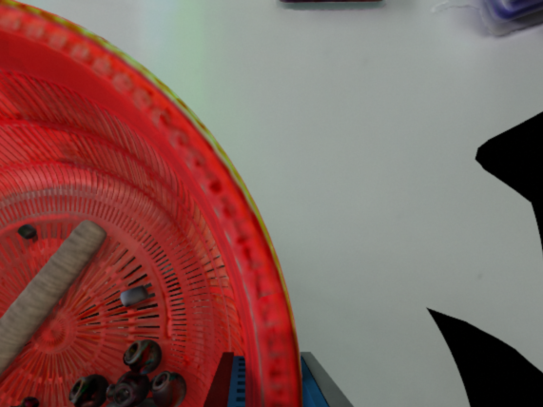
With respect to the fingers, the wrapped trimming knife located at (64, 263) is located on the left.
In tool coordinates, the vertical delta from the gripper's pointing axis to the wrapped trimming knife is 0.04 m up.
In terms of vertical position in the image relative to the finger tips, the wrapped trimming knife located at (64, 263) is further up.
